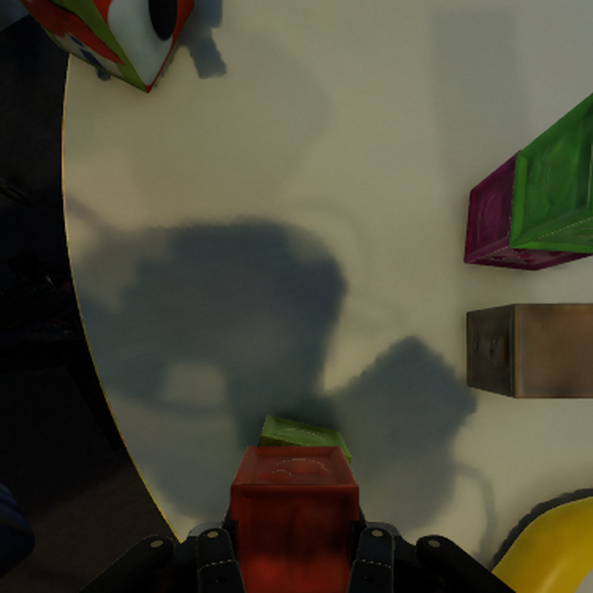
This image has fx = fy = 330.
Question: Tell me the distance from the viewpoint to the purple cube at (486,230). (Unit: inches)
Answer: 9.0 in

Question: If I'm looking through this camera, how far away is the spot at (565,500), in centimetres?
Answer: 22.1 cm

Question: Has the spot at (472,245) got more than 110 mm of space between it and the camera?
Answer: Yes

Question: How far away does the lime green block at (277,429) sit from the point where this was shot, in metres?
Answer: 0.204 m

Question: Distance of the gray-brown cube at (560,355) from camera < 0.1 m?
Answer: No

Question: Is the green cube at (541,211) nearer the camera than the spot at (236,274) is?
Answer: Yes

